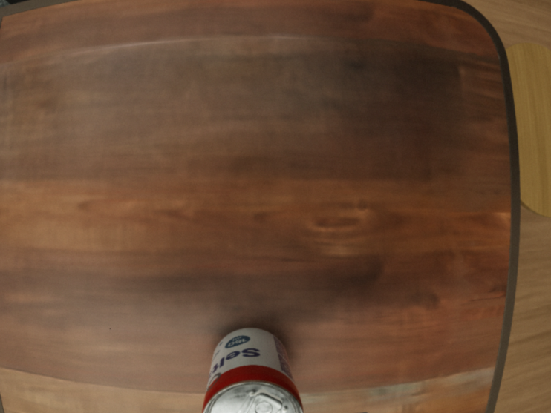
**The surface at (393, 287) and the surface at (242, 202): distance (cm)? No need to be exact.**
~13 cm

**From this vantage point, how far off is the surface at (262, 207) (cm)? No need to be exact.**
~25 cm

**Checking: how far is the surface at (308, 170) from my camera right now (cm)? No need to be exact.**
~26 cm

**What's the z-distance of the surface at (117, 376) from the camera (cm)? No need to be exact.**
~24 cm

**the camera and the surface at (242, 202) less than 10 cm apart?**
No

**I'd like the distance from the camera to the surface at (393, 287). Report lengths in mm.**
~263 mm

